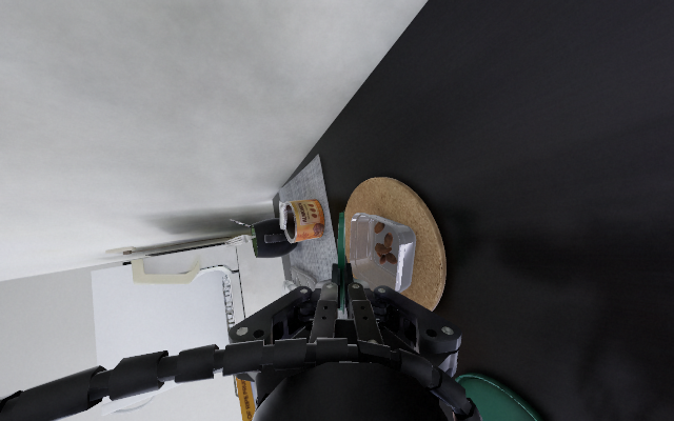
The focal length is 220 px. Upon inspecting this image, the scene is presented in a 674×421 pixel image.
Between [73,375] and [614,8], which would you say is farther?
[614,8]

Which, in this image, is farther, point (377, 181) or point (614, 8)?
point (377, 181)

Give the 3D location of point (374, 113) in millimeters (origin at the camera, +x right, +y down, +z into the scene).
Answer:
(48, -124, 282)

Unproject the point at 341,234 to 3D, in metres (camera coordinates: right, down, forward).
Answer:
(0.004, 0.021, 0.196)

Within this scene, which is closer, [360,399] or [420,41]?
[360,399]

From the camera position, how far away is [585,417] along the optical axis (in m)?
0.14

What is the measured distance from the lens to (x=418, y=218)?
226 millimetres

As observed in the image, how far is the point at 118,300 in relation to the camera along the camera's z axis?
124.7cm

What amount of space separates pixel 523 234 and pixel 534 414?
0.13m

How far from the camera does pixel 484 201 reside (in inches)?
7.03

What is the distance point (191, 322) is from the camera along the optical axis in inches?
54.26

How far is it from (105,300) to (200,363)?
174.6cm

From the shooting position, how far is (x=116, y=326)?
48.22 inches

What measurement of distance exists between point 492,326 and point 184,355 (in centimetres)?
21.7

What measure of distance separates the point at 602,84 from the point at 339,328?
196mm

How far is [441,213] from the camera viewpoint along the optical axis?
214 millimetres

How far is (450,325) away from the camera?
0.12 meters
